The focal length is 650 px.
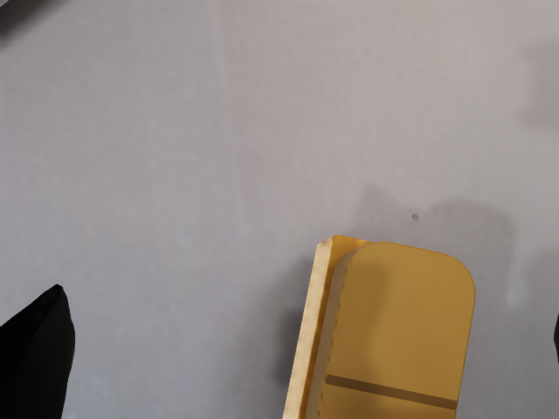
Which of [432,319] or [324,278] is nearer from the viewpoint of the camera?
[432,319]

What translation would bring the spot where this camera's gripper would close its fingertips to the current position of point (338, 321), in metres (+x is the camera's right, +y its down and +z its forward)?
(0.007, 0.008, 0.044)

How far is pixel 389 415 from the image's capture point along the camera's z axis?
0.13 meters

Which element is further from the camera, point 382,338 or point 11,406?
point 382,338

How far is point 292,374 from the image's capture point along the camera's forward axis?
0.18 meters

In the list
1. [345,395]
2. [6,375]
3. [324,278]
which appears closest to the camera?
[6,375]

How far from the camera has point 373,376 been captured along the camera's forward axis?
13.2cm

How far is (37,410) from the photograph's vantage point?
0.07m

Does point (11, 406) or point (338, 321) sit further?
point (338, 321)

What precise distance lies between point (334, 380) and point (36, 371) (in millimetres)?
71

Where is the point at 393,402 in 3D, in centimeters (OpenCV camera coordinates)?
(2.3, 3.9, 13.1)

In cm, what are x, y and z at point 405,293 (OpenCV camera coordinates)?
(2.6, 1.7, 13.4)

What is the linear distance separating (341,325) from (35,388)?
71 mm

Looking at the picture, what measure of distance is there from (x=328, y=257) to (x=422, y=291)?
0.03 metres

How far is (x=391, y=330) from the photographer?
133mm

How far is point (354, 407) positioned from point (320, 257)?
5.2cm

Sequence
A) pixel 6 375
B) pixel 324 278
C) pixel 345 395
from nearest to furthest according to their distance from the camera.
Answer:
pixel 6 375, pixel 345 395, pixel 324 278

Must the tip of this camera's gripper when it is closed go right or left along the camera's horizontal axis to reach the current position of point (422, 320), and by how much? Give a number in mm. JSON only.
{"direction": "right", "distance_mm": 24}

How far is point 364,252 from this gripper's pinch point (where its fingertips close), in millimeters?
48

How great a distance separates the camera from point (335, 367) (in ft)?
0.43

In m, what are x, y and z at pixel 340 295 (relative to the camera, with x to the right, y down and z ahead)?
(0.012, 0.018, 0.134)

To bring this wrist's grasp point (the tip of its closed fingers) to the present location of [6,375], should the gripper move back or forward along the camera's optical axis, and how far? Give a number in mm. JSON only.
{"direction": "back", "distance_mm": 21}

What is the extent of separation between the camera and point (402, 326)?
133 mm

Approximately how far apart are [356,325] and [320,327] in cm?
2.0

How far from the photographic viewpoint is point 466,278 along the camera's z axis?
0.443ft

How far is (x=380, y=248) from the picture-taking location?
0.442 feet
